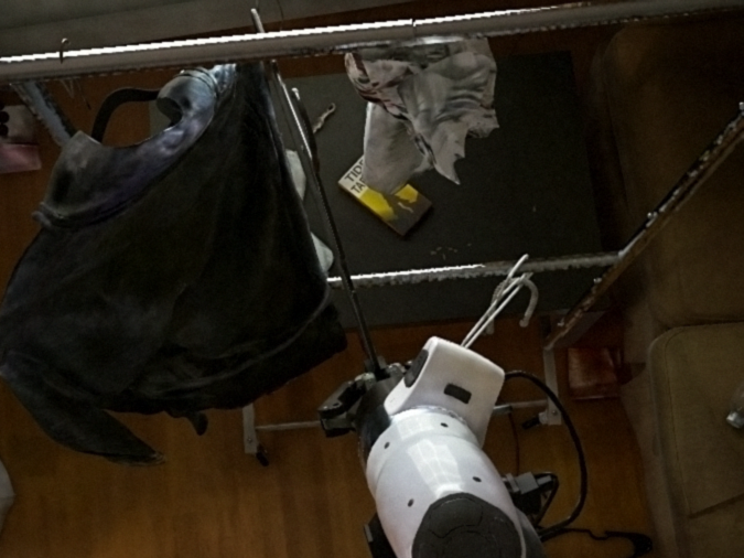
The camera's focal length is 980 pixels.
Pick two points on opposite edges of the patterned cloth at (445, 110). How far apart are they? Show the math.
Real size ~ 13.6 cm
Endpoints: (366, 122), (493, 103)
Size in pixels = sqrt((493 - 366)**2 + (122 - 103)**2) = 128 px
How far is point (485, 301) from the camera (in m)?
1.973
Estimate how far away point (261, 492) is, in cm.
236.5
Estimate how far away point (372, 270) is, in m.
2.000
